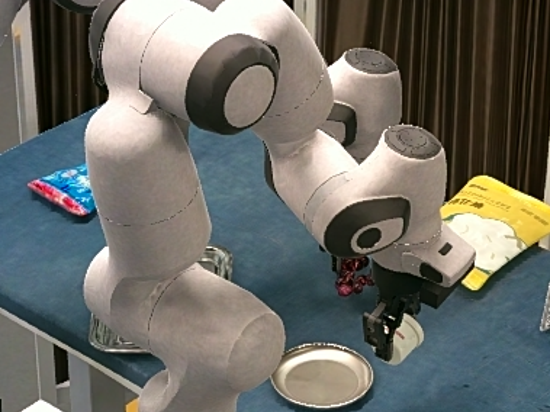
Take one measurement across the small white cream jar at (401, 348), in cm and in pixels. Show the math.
True size: about 5.0 cm
Opposite edges: (397, 363), (409, 326)
Size in pixels = sqrt((409 - 397)^2 + (363 - 326)^2) = 39 px
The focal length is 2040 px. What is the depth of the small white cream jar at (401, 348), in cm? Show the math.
Depth = focal length * true size / size in pixels = 2040 * 5.0 / 39 = 261.5 cm
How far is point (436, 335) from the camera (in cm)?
280.4
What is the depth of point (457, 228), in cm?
295.4
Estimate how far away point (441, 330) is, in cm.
281.6
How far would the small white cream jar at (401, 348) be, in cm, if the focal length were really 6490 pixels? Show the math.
Depth = focal length * true size / size in pixels = 6490 * 5.0 / 39 = 832.1 cm
